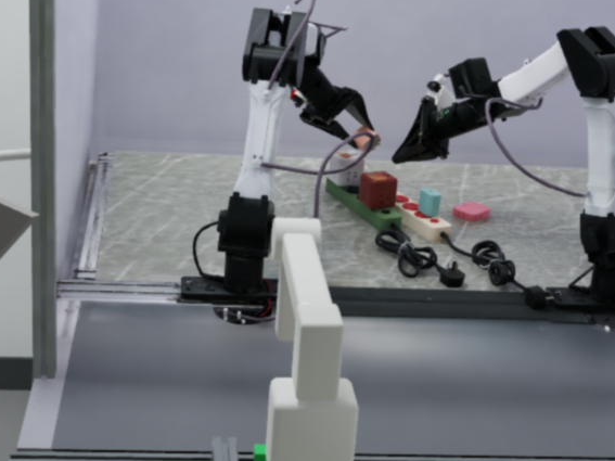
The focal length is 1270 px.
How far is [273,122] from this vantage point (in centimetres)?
203.0

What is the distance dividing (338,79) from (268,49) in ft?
2.38

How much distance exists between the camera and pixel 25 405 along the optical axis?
125.88 inches

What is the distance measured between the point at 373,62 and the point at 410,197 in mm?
354

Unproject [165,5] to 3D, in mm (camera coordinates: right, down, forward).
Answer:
(-300, -474, 2673)

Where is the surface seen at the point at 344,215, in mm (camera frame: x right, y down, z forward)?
(71, -29, 2454)

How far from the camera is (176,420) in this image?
166.4 centimetres

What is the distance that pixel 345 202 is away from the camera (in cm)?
249.9

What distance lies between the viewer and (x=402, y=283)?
2161 mm

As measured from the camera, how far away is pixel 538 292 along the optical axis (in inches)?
81.66

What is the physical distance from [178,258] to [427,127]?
20.52 inches

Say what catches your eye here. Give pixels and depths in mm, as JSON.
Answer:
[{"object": "red cube plug", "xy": [384, 193], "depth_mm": 2393}, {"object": "light blue plug", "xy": [427, 200], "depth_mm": 2376}, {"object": "pink plug", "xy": [472, 212], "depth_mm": 2473}]

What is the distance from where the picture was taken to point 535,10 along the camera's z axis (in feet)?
8.96

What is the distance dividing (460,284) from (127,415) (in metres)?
0.72

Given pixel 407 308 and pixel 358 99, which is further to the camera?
pixel 358 99

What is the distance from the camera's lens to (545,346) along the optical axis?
1.96m

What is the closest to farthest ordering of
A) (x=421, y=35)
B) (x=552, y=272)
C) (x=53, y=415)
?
(x=53, y=415) → (x=552, y=272) → (x=421, y=35)

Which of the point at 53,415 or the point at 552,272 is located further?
the point at 552,272
